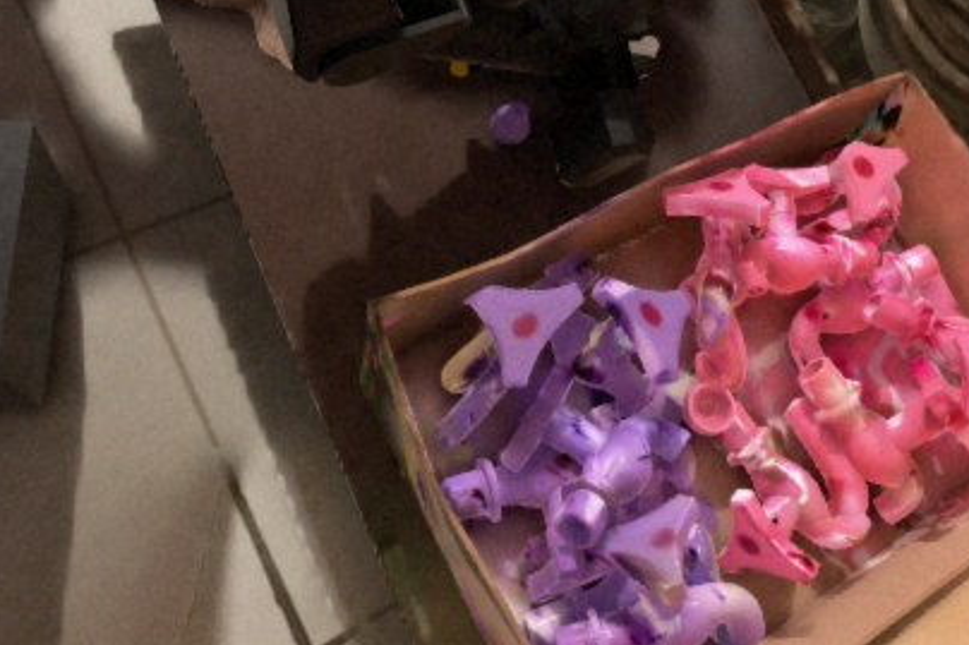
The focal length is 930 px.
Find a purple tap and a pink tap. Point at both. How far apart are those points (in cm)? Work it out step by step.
Purple tap: at (593, 511), depth ≈ 37.4 cm
Pink tap: at (768, 257), depth ≈ 45.0 cm
Gap in the image plane ≈ 13.0 cm
Depth gap = 45.0 - 37.4 = 7.6 cm
Straight-line distance = sqrt(gap in the image plane^2 + depth gap^2) = sqrt(13.0^2 + 7.6^2) = 15.1 cm
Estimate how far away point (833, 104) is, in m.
0.49
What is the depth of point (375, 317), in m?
0.37
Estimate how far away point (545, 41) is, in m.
0.52
